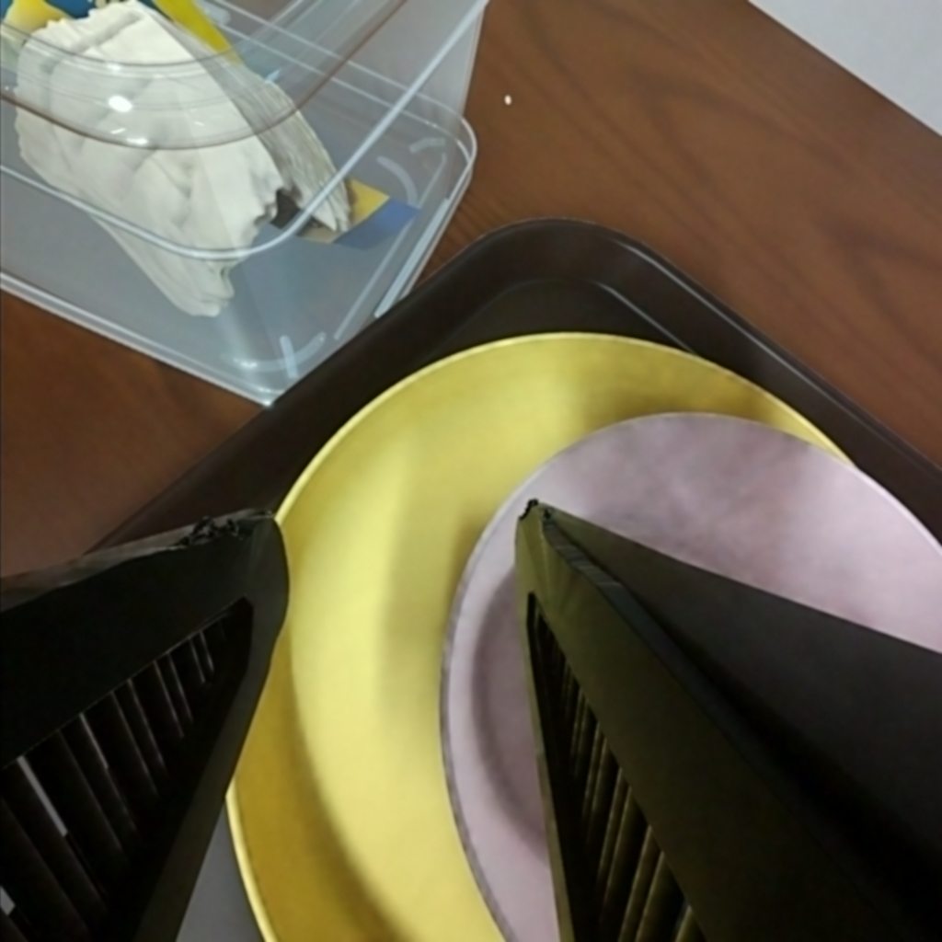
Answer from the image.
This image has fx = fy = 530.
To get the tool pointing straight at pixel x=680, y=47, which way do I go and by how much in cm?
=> 11.1 centimeters right, then 11.3 centimeters up
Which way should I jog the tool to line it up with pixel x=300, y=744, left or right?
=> Left
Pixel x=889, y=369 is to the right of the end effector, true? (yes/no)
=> Yes
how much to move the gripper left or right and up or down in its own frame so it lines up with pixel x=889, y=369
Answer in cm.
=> 17.3 centimeters right, then 1.5 centimeters down
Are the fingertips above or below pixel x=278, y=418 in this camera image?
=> Below
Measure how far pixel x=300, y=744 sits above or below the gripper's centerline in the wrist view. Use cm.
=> 7.3 centimeters down
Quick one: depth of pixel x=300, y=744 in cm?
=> 12.6 centimeters
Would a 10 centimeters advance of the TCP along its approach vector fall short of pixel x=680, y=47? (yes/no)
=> Yes
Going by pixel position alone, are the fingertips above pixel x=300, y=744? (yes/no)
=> Yes
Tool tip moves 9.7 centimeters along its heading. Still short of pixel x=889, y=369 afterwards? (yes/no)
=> Yes
